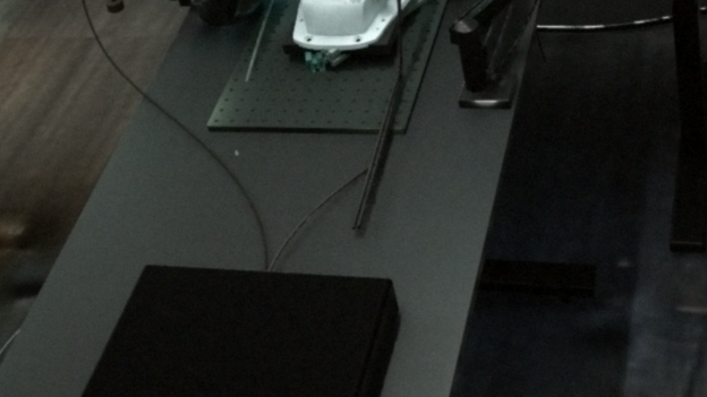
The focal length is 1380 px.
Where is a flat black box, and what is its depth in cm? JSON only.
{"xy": [169, 381], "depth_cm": 159.4}
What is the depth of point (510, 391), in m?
2.48
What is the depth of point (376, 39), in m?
2.07
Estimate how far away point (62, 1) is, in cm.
404.9
